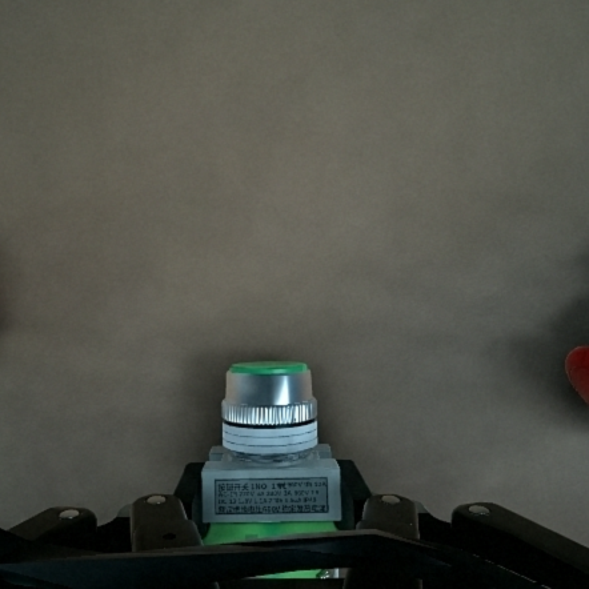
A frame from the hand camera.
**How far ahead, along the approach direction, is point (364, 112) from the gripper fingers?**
0.3 inches

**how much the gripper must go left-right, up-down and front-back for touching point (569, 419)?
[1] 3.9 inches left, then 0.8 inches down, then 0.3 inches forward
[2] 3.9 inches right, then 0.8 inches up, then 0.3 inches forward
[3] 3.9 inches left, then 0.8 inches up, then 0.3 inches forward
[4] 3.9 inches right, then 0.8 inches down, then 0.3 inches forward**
[2]

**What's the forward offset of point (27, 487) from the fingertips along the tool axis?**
0.3 inches

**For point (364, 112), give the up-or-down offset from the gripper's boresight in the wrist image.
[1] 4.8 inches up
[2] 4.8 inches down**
[1]

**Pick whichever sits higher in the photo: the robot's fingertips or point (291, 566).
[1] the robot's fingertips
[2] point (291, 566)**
[1]

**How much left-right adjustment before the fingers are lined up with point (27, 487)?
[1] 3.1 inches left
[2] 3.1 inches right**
[1]

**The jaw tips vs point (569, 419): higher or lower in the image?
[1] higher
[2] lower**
[2]

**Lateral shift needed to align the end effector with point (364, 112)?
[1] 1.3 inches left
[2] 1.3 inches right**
[2]

